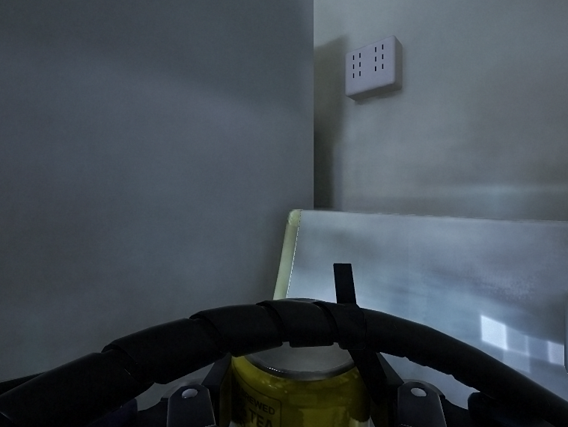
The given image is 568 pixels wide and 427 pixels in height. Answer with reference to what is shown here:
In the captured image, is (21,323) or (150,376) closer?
(150,376)

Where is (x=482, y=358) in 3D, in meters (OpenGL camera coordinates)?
(0.058, -0.042, -0.078)

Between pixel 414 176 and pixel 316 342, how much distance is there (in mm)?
430

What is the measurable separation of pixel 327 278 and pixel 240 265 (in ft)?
0.36

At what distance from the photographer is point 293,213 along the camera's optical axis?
339 mm

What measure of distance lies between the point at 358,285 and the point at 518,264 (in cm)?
12.7

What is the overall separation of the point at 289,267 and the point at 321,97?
39.0 centimetres

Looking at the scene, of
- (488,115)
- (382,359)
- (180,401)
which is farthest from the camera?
(488,115)

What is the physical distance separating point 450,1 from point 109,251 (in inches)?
22.10

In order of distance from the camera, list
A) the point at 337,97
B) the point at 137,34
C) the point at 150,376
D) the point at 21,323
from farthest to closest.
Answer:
1. the point at 337,97
2. the point at 137,34
3. the point at 21,323
4. the point at 150,376

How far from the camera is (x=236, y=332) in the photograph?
6.3 cm

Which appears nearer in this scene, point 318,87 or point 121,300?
point 121,300

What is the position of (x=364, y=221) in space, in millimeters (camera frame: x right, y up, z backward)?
(85, -7, -272)

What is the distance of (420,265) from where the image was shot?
23.1 cm

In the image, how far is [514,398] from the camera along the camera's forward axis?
0.07 metres

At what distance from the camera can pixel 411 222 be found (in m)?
0.24

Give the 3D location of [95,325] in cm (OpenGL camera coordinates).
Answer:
(-15.3, -9.0, -22.9)

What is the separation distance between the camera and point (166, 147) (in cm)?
25.8

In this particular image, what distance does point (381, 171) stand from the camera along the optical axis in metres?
0.47

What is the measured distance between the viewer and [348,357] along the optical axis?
10.0cm

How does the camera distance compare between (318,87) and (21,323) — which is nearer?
(21,323)

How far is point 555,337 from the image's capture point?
170mm

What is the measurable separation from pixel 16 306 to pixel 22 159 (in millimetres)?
102
